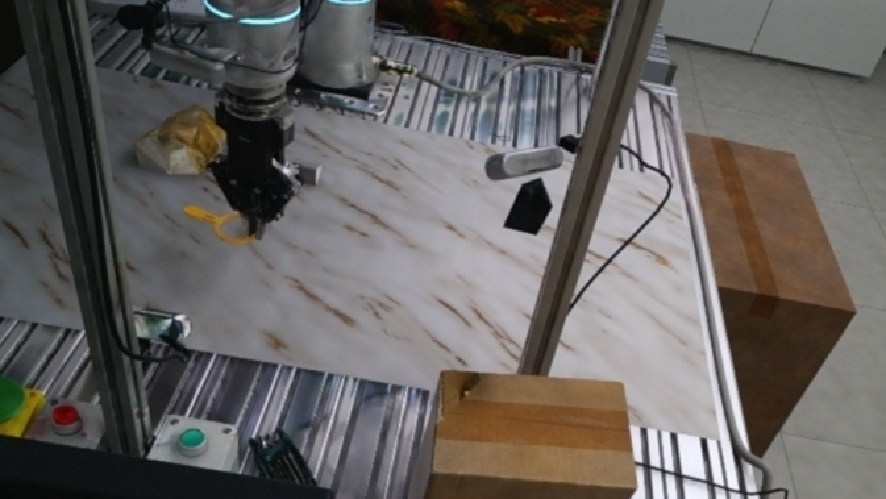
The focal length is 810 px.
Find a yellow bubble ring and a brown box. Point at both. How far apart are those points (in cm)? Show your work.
Yellow bubble ring: pixel (198, 212), depth ~ 110.8 cm
Brown box: pixel (471, 491), depth ~ 72.3 cm
Difference in the image plane ~ 47.9 cm
Depth difference = 110.8 - 72.3 = 38.5 cm
Distance = sqrt(difference in the image plane**2 + depth difference**2) = sqrt(47.9**2 + 38.5**2) = 61.5 cm
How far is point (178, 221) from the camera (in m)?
1.169
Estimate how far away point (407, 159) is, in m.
1.395
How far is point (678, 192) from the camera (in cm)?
147.7
